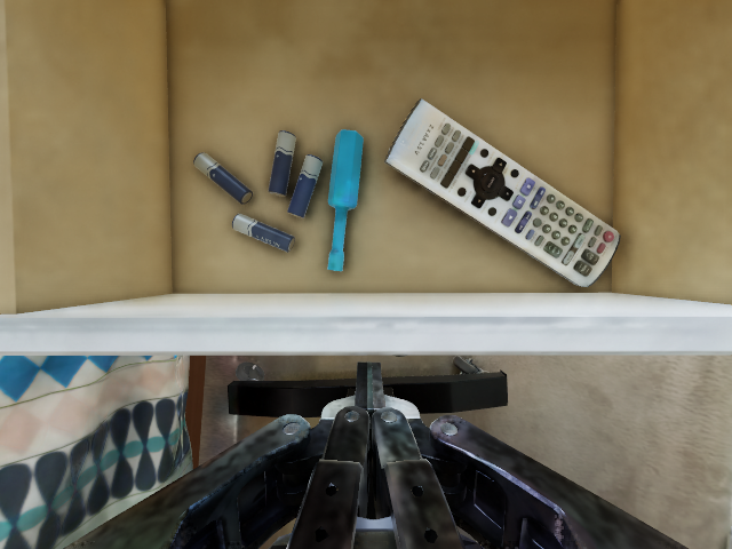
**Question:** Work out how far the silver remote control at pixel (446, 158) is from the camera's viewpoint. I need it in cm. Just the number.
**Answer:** 20.0

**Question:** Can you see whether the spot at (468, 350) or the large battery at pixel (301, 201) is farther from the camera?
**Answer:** large battery at pixel (301, 201)

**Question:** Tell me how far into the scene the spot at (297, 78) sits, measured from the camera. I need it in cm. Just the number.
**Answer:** 23.0

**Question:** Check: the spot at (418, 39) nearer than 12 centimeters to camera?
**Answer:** no

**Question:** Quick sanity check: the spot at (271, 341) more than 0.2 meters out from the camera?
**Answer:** no

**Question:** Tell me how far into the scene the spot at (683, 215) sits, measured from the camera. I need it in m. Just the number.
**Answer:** 0.179

